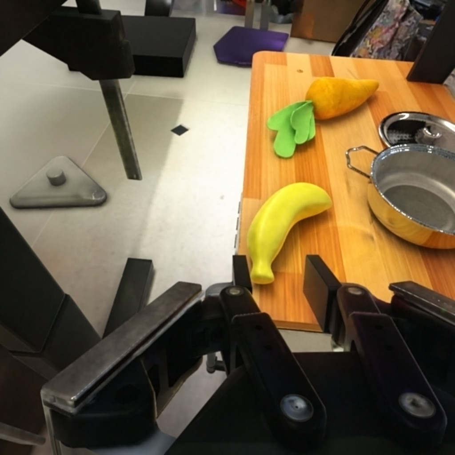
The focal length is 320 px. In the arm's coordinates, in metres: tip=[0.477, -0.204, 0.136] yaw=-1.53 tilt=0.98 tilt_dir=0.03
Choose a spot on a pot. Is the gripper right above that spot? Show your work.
Pot: pixel (418, 199)
Going straight down, the gripper lands at: (261, 312)
Error right in the picture ≈ 0.143 m
Error up in the picture ≈ 0.101 m
Picture right, in the arm's axes = (cos(yaw), sin(yaw)) = (cos(-1.53), sin(-1.53)) = (0.041, -0.999)
Picture up, in the arm's axes = (-sin(yaw), cos(yaw)) = (0.999, 0.041)
Move = error right × picture right + error up × picture up = 0.143 × (0.041, -0.999) + 0.101 × (0.999, 0.041) = (0.107, -0.139) m
New position = tip + move = (0.477, -0.204) + (0.107, -0.139) = (0.584, -0.343) m
Distance to move = √(0.107² + (-0.139)²) = 0.175 m
Lined up (within 0.02 m)? 0.175 ≥ 0.02, so no
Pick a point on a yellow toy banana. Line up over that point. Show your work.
Yellow toy banana: pixel (262, 244)
Going straight down, the gripper lands at: (261, 312)
Error right in the picture ≈ 0.000 m
Error up in the picture ≈ 0.036 m
Picture right, in the arm's axes = (cos(yaw), sin(yaw)) = (cos(-1.53), sin(-1.53)) = (0.041, -0.999)
Picture up, in the arm's axes = (-sin(yaw), cos(yaw)) = (0.999, 0.041)
Move = error right × picture right + error up × picture up = 0.000 × (0.041, -0.999) + 0.036 × (0.999, 0.041) = (0.036, 0.001) m
New position = tip + move = (0.477, -0.204) + (0.036, 0.001) = (0.513, -0.203) m
Distance to move = √(0.036² + 0.001²) = 0.036 m
Lined up to begin with (within 0.02 m)? 0.036 ≥ 0.02, so no
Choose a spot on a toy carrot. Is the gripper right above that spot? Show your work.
Toy carrot: pixel (343, 93)
Going straight down, the gripper lands at: (261, 312)
Error right in the picture ≈ 0.097 m
Error up in the picture ≈ 0.221 m
Picture right, in the arm's axes = (cos(yaw), sin(yaw)) = (cos(-1.53), sin(-1.53)) = (0.041, -0.999)
Picture up, in the arm's axes = (-sin(yaw), cos(yaw)) = (0.999, 0.041)
Move = error right × picture right + error up × picture up = 0.097 × (0.041, -0.999) + 0.221 × (0.999, 0.041) = (0.225, -0.088) m
New position = tip + move = (0.477, -0.204) + (0.225, -0.088) = (0.702, -0.292) m
Distance to move = √(0.225² + (-0.088)²) = 0.242 m
Lined up (within 0.02 m)? 0.242 ≥ 0.02, so no
